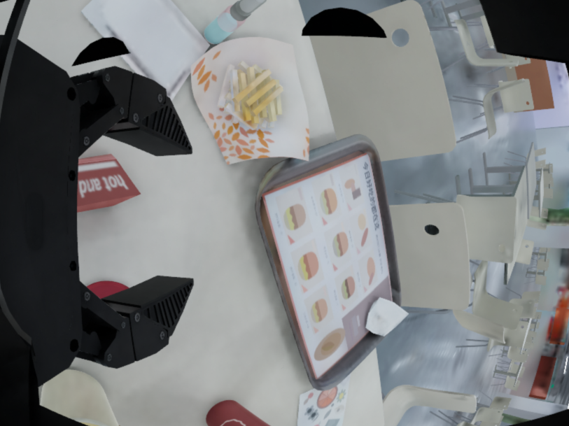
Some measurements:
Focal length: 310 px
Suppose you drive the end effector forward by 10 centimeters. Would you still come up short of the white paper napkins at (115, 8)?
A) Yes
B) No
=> B
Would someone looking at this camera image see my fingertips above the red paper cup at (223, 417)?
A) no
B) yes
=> B
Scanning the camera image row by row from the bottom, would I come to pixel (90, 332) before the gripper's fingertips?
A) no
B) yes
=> B
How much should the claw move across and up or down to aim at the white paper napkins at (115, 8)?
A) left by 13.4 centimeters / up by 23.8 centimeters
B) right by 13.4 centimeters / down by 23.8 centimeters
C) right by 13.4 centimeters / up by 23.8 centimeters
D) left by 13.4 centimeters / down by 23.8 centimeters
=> A
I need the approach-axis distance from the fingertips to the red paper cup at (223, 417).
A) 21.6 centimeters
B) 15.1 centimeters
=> B
